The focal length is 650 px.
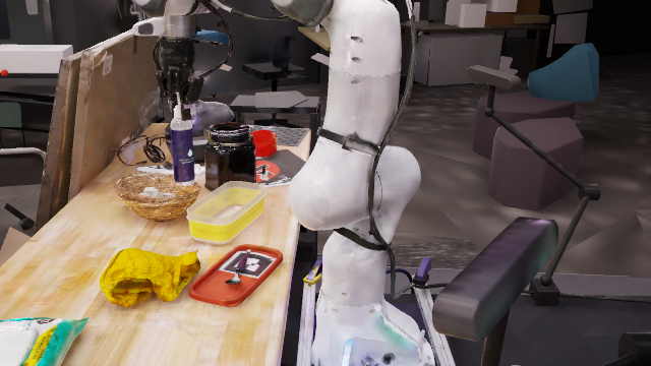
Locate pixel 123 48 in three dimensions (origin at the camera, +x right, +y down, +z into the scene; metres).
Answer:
(-0.586, -0.391, 1.886)

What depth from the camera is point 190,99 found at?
1.389m

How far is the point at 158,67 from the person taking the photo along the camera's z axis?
1491 mm

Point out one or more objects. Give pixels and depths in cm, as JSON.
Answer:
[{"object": "yellow cloth", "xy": [166, 271], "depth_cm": 123.4}, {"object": "red tub lid", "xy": [261, 263], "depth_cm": 137.3}, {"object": "black canister", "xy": [232, 165], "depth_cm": 171.8}, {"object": "purple pump bottle", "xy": [180, 173], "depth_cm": 146.1}, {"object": "clear plastic container", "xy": [230, 199], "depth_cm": 165.4}]

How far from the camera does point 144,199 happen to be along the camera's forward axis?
1527mm

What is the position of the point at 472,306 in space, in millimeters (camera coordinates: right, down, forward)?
(94, 79, 413)

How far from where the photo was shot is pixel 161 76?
1430 millimetres

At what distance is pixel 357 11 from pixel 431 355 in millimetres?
629

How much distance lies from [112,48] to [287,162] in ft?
1.985

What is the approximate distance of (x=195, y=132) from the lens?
7.122ft

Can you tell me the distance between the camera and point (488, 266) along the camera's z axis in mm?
460

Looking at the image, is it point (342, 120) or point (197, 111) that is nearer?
point (342, 120)

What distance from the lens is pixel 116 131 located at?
200.4 cm

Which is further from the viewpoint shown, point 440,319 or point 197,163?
point 197,163

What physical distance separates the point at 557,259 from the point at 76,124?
1.231 metres

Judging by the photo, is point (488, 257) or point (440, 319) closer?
point (440, 319)

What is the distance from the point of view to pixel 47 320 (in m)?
1.070

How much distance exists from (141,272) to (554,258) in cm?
90.3
